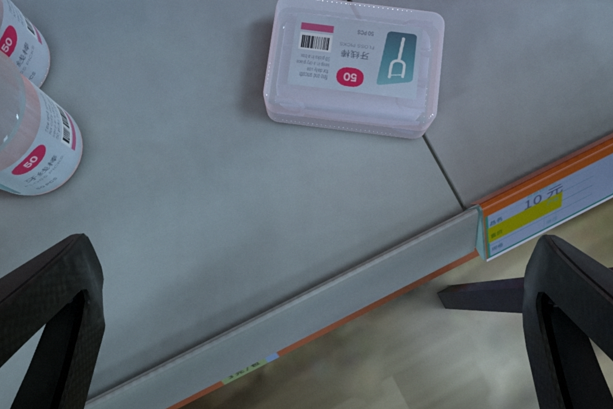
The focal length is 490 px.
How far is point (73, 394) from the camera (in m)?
0.096
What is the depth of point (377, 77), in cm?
22.7
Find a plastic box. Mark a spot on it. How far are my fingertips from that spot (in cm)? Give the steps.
Where the fingertips would meet: pixel (310, 258), depth ≈ 10.7 cm
Plastic box: pixel (357, 47), depth ≈ 22.9 cm
Ahead = object depth - fingertip depth = 22.9 - 10.7 = 12.2 cm
Right of the fingertips ≈ 2.2 cm
Down from the fingertips ≈ -9.0 cm
Straight-line distance = sqrt(ahead^2 + right^2 + down^2) = sqrt(12.2^2 + 2.2^2 + (-9.0)^2) = 15.3 cm
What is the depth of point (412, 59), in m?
0.228
